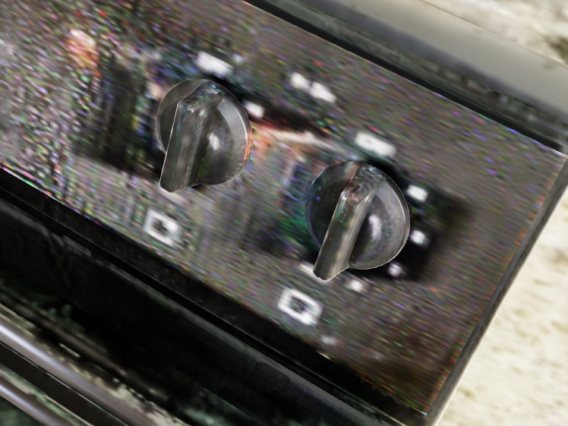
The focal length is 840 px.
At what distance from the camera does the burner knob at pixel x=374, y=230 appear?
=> Approximately 322 mm
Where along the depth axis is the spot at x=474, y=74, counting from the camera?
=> Approximately 298 mm
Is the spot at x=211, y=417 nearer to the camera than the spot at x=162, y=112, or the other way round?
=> The spot at x=162, y=112
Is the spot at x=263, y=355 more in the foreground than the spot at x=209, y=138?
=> No
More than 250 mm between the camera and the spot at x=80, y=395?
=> Yes
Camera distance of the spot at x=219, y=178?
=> Approximately 346 mm
